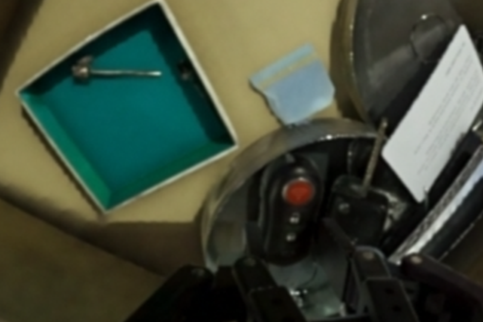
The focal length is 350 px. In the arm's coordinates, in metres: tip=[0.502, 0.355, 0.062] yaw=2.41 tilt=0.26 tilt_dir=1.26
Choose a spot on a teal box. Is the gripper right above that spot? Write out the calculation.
Teal box: pixel (173, 125)
Spot straight below the gripper: (284, 231)
Gap right in the image ≈ -0.050 m
Gap up in the image ≈ 0.052 m
Image right, in the arm's axes = (cos(yaw), sin(yaw)) = (cos(2.41), sin(2.41)) = (-0.744, 0.668)
Image up, in the arm's axes = (-sin(yaw), cos(yaw)) = (-0.668, -0.744)
Move = gap right × image right + gap up × image up = -0.050 × (-0.744, 0.668) + 0.052 × (-0.668, -0.744) = (0.002, -0.072) m
Target = tip + move = (0.502, 0.355) + (0.002, -0.072) = (0.504, 0.283) m
Distance to move = √(0.002² + (-0.072)²) = 0.072 m
Lined up (within 0.02 m)? 0.072 ≥ 0.02, so no
